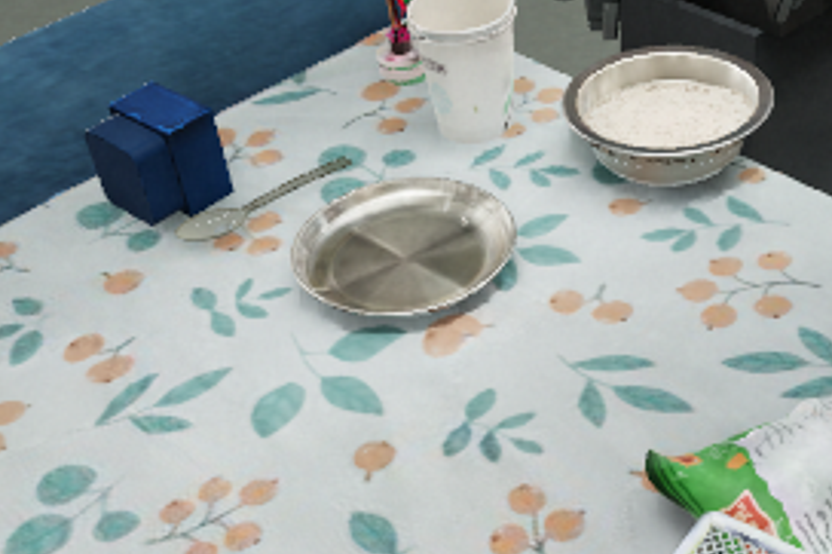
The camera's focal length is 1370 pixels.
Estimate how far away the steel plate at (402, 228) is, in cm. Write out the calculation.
True size ≈ 13.6 cm
Edges: (291, 247), (513, 247)
Size in the image = 513 - 291 = 222 px
Depth = focal length × true size / size in the image = 1370 × 13.6 / 222 = 83.9 cm
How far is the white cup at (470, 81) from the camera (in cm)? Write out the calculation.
True size ≈ 5.8 cm
Edges: (428, 89), (513, 73)
Size in the image = √((513 - 428)² + (89 - 73)²) = 86 px
Depth = focal length × true size / size in the image = 1370 × 5.8 / 86 = 92.4 cm
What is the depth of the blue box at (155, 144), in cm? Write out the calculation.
True size ≈ 8.4 cm
Edges: (137, 89), (177, 210)
Size in the image = √((177 - 137)² + (210 - 89)²) = 127 px
Depth = focal length × true size / size in the image = 1370 × 8.4 / 127 = 90.6 cm
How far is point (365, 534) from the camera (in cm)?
67.4
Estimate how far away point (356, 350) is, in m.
0.778
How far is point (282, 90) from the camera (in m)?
1.000
